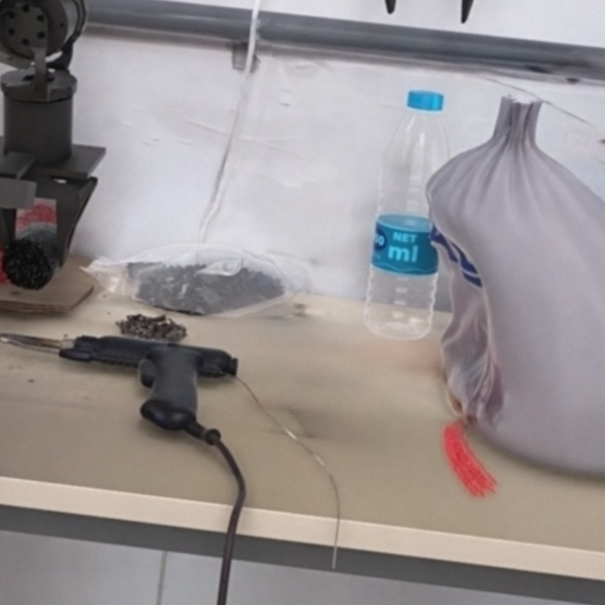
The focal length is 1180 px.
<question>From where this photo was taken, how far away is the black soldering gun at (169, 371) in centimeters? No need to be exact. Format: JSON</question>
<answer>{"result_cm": 88}</answer>
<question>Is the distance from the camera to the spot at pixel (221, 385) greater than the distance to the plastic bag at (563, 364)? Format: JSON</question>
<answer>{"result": true}</answer>
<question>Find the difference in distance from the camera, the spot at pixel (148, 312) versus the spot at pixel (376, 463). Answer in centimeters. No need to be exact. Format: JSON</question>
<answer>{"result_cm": 26}</answer>
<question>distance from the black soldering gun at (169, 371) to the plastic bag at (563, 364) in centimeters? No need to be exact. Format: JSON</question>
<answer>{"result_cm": 29}</answer>
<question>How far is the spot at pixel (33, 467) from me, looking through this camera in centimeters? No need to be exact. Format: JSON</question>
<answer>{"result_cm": 77}</answer>
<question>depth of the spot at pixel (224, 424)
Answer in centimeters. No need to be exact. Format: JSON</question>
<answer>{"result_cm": 86}</answer>
